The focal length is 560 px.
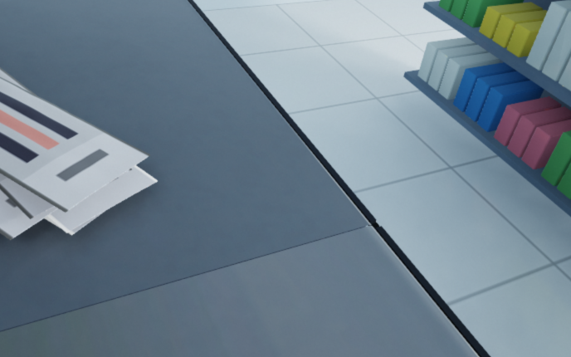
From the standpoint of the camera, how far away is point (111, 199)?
1.066ft

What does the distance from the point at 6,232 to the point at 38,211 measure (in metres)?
0.019

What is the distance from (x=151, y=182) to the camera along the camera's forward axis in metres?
0.341

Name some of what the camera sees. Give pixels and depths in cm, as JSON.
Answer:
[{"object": "flat striped rectangle", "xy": [74, 162], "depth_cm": 31.7}]

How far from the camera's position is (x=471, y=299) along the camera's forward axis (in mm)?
1898

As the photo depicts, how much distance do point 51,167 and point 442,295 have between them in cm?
176.5

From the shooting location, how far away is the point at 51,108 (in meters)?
0.354

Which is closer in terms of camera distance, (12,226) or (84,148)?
(12,226)

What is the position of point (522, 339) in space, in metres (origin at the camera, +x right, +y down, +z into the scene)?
(0.762, 0.516, 1.794)

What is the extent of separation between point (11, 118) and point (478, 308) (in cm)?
179.8

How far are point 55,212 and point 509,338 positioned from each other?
1775 millimetres

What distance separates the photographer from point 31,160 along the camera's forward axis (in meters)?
0.313

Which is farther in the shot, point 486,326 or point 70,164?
point 486,326

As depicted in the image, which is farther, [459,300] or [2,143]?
[459,300]

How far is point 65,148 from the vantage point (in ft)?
1.065

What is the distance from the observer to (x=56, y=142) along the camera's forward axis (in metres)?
0.327

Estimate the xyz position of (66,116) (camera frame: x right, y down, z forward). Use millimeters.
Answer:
(-138, -39, 350)

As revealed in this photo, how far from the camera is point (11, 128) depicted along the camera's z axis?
1.087ft
